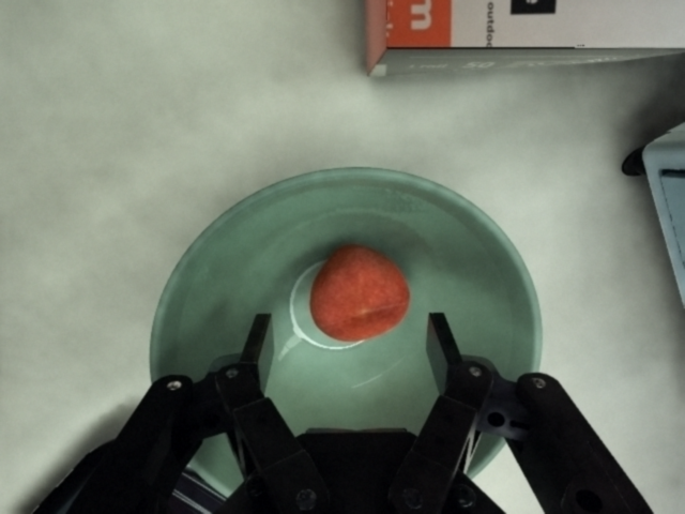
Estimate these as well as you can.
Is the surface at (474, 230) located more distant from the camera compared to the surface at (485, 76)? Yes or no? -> No.
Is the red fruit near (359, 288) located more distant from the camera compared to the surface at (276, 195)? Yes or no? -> Yes.
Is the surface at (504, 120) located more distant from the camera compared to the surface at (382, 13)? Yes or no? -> Yes.
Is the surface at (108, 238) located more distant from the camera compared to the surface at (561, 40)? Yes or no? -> Yes.
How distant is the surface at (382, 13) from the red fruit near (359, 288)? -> 12.2 centimeters.
